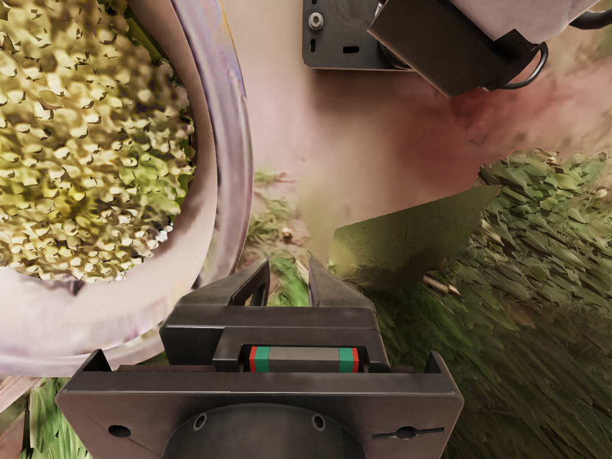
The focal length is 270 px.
fingers closest to the leafy foliage at (583,452) or point (17,13): point (17,13)
point (357,94) vert. offset from the tool axis, wrist cam: up: 10 cm
Tool tip up/down in camera frame to point (291,6): up
